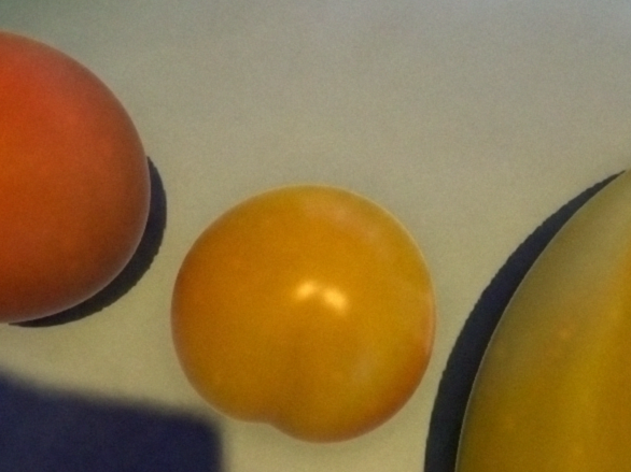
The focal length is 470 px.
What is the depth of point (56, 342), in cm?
13.9
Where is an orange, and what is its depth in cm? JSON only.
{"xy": [0, 142], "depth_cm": 9.0}
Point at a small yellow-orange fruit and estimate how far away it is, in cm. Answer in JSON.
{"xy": [283, 324], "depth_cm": 8.4}
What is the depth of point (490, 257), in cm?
14.6
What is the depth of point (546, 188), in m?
0.157
